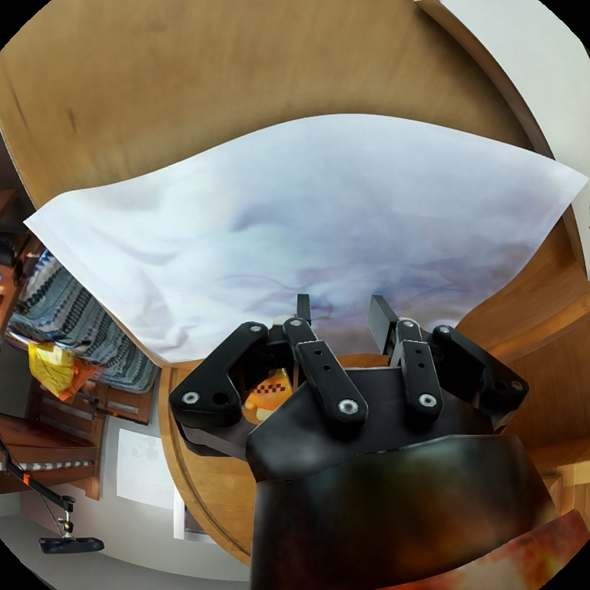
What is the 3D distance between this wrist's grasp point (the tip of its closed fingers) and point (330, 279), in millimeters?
30

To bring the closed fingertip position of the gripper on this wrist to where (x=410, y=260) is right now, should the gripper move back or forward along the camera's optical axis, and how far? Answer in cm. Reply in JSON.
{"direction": "back", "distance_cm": 4.6}

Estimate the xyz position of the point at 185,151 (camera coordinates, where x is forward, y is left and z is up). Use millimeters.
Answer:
(81, 40, 53)

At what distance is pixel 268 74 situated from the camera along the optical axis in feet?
0.193

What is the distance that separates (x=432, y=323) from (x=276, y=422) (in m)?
0.158

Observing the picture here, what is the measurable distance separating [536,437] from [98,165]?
469 mm

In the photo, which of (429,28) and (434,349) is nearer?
(429,28)

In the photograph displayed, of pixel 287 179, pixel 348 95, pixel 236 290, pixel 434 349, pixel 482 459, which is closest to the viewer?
pixel 482 459

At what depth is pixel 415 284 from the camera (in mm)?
144

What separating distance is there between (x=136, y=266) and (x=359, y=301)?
0.140 m

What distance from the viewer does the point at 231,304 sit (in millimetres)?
173

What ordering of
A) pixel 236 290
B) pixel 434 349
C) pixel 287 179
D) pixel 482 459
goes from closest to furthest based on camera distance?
pixel 482 459, pixel 287 179, pixel 434 349, pixel 236 290

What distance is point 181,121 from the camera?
0.071 meters

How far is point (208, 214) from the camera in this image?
0.309 ft

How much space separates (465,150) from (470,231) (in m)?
0.042

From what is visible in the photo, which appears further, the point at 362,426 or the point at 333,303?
the point at 333,303

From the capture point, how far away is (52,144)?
65 millimetres

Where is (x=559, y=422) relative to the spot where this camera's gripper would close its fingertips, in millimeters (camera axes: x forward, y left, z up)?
(3, -285, -143)

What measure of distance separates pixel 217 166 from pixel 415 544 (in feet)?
0.325

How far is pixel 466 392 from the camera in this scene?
100 mm

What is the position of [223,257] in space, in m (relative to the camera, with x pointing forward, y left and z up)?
(0.126, 0.035, 0.018)

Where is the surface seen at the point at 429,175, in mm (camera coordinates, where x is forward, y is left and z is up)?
(75, -45, 40)

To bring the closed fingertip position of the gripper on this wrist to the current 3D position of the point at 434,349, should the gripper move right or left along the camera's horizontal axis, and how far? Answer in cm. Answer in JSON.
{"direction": "right", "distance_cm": 4.0}

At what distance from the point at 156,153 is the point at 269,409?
25.9cm

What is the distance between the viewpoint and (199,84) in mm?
60

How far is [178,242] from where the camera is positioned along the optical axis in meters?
0.108

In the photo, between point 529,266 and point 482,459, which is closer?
point 482,459
